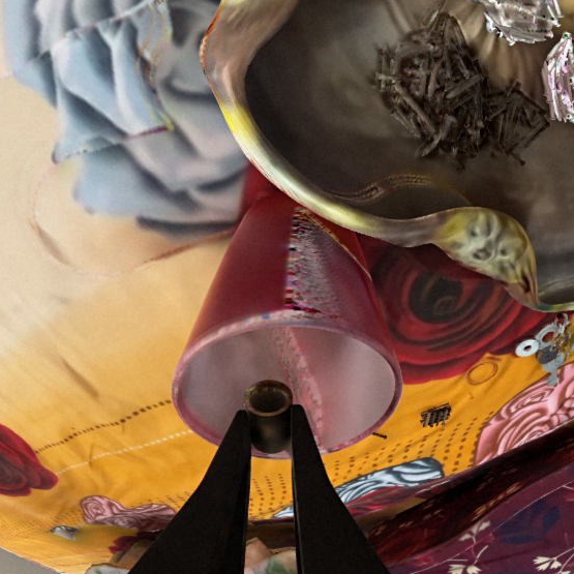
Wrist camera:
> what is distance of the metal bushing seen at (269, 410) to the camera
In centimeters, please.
12.1 centimeters
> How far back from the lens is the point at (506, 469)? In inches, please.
15.6 inches
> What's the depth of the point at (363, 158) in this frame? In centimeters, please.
14.9 centimeters
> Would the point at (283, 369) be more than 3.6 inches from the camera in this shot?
Yes
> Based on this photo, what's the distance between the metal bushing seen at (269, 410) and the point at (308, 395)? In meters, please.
0.043 meters
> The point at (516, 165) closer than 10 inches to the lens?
Yes
